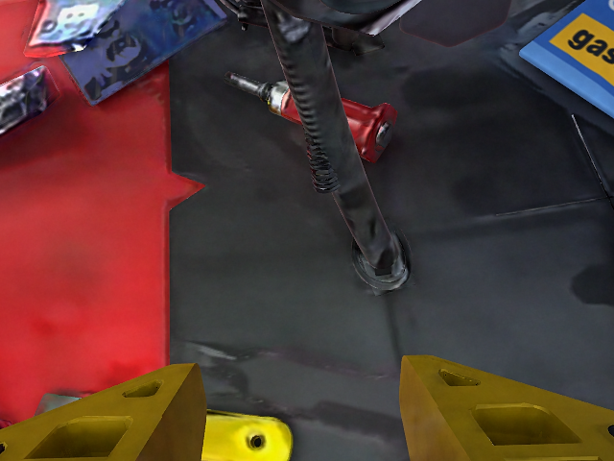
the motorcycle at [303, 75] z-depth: 24.9 centimetres
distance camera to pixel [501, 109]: 44.5 centimetres
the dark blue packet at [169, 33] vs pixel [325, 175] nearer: pixel [325, 175]
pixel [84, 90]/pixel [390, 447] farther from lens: pixel [84, 90]
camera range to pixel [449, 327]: 36.3 centimetres
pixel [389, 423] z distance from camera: 33.8 centimetres
